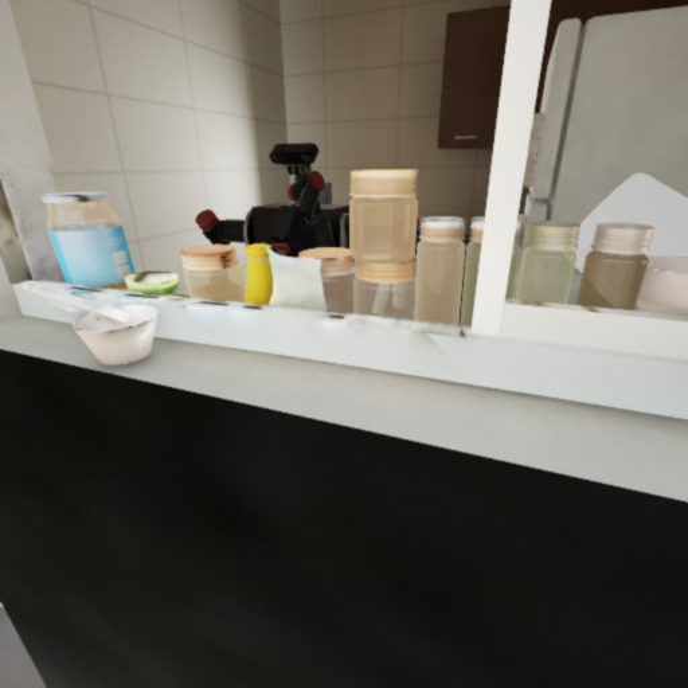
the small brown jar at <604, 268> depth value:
12.5 in
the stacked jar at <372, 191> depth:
14.1 in
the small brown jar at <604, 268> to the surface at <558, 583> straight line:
9.4 in
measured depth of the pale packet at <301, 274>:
16.5 in
